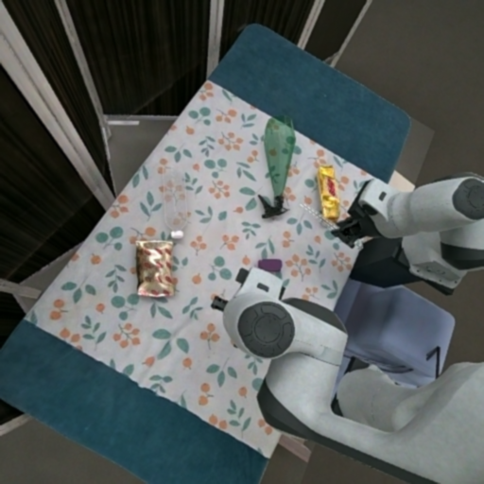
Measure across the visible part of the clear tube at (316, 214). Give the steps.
Real size ≈ 11.1 cm
Edges: (300, 203), (335, 228)
Size in the image = √((335 - 300)² + (228 - 203)²) = 43 px
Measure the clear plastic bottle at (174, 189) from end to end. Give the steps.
Real size ≈ 19.7 cm
Edges: (173, 161), (176, 230)
Size in the image = √((176 - 173)² + (230 - 161)²) = 69 px
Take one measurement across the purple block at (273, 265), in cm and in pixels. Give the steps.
Real size ≈ 6.9 cm
Edges: (258, 265), (282, 265)
Size in the image = 282 - 258 = 24 px
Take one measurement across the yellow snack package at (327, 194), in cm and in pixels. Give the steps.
Real size ≈ 5.8 cm
Edges: (320, 195), (338, 193)
Size in the image = √((338 - 320)² + (195 - 193)²) = 18 px
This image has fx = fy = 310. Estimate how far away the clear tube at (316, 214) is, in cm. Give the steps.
Depth = focal length · real size / size in the image = 310 · 11.1 / 43 = 80.0 cm
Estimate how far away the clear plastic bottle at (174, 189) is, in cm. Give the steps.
Depth = focal length · real size / size in the image = 310 · 19.7 / 69 = 88.5 cm
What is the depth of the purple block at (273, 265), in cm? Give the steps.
Depth = focal length · real size / size in the image = 310 · 6.9 / 24 = 89.1 cm
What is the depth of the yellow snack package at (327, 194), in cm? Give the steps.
Depth = focal length · real size / size in the image = 310 · 5.8 / 18 = 99.9 cm
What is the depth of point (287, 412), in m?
0.41
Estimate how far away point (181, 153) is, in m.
0.97
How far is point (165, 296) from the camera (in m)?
0.85
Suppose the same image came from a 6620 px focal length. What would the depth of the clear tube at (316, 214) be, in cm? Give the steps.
Depth = focal length · real size / size in the image = 6620 · 11.1 / 43 = 1708.9 cm
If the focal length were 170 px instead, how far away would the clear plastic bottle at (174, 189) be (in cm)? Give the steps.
Depth = focal length · real size / size in the image = 170 · 19.7 / 69 = 48.5 cm
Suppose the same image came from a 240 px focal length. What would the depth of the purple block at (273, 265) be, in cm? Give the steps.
Depth = focal length · real size / size in the image = 240 · 6.9 / 24 = 69.0 cm
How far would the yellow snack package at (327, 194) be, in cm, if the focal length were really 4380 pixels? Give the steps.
Depth = focal length · real size / size in the image = 4380 · 5.8 / 18 = 1411.3 cm
